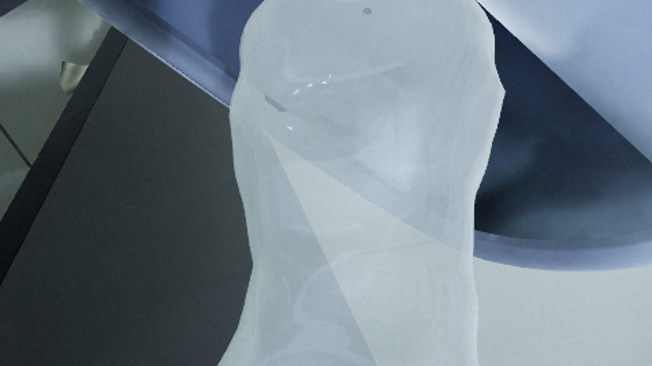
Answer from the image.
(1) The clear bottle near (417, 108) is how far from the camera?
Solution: 118 mm
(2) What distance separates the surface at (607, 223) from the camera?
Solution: 152 mm
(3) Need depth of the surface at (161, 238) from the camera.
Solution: 301 mm
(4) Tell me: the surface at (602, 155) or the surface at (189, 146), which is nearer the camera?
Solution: the surface at (602, 155)
